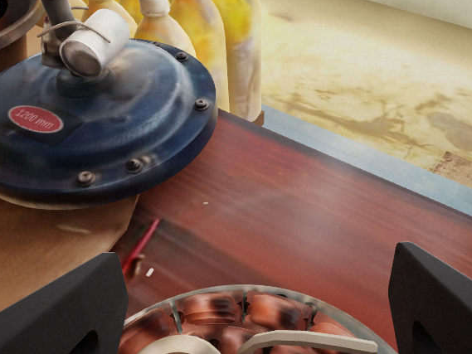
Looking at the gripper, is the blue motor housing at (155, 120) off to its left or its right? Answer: Left.
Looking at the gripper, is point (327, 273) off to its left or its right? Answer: Right.
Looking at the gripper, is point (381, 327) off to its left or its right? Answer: Right.
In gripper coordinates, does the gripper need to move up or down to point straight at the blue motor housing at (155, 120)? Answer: Down.
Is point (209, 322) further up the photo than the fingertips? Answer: No.
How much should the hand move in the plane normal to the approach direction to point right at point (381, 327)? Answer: Right: 70 mm; down: 149 mm.
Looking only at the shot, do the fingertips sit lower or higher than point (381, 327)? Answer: Higher.
